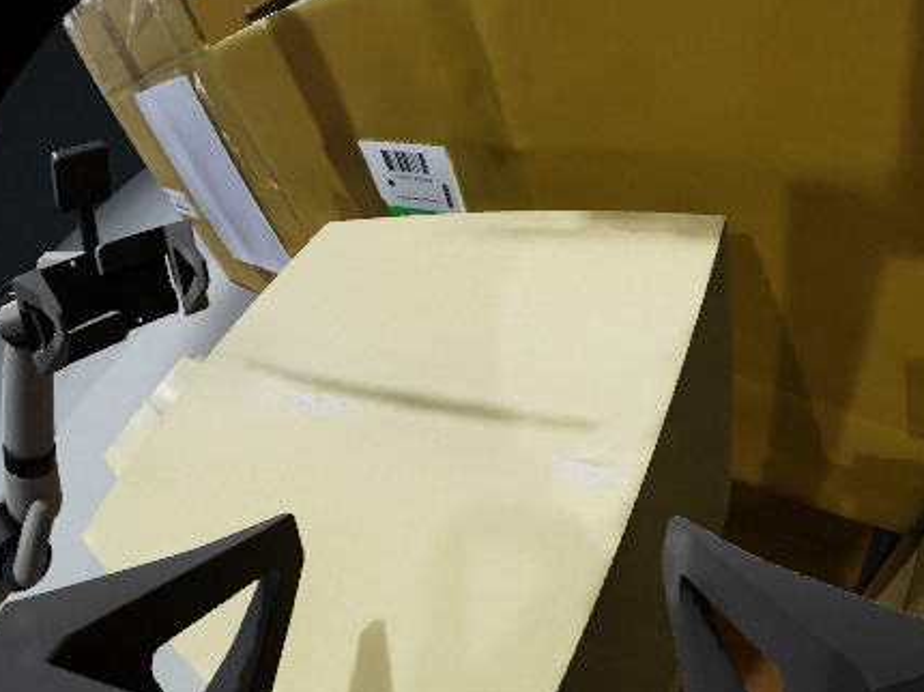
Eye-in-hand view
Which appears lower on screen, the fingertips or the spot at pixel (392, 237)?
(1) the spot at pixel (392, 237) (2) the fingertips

2

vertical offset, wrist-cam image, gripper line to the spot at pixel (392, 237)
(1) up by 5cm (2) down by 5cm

1

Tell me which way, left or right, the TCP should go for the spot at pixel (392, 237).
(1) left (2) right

1

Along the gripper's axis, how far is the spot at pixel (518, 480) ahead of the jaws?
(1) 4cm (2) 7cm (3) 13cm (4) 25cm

1

